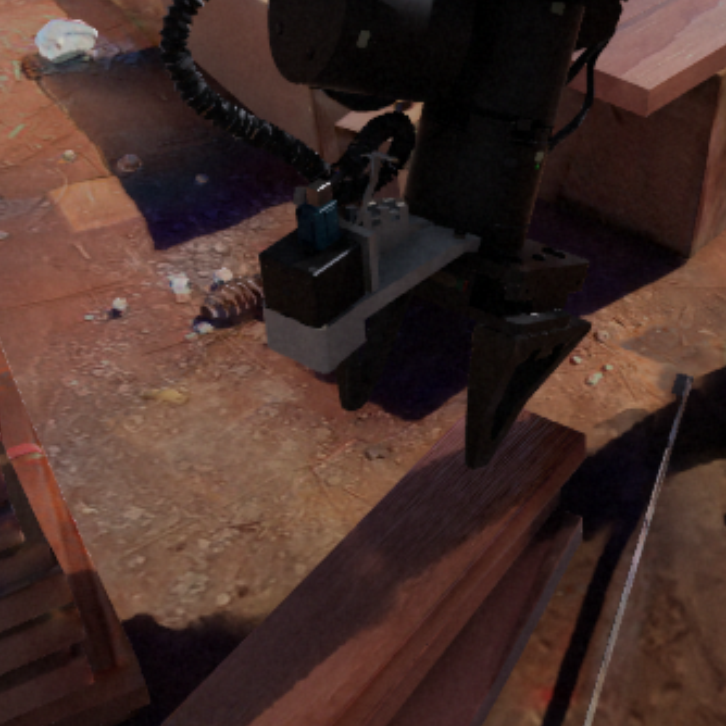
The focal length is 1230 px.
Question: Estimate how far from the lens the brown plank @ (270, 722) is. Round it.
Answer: Roughly 0.53 m

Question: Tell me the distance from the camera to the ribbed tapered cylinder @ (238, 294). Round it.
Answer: Roughly 0.84 m

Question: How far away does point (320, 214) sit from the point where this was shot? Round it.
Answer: Roughly 0.45 m

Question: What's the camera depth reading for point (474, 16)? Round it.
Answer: Roughly 0.49 m

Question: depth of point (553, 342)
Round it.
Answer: Roughly 0.53 m

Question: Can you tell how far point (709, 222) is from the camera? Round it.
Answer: Roughly 0.85 m

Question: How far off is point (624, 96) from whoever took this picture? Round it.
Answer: Roughly 0.72 m

